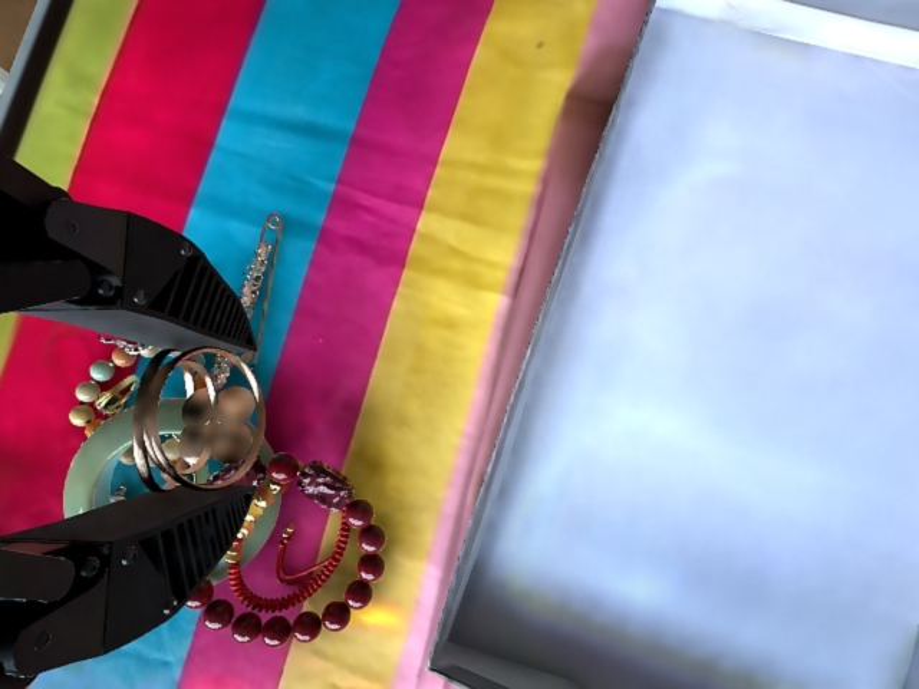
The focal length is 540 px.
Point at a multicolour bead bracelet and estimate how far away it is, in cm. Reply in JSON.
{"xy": [101, 366], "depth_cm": 25.2}
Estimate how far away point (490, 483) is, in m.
0.209
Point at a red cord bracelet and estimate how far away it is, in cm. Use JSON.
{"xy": [270, 487], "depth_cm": 22.1}
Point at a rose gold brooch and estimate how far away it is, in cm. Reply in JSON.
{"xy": [262, 254], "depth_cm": 25.0}
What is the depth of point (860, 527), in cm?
21.4
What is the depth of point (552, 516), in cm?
22.8
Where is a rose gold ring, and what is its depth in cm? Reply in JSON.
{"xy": [204, 437], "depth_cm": 17.1}
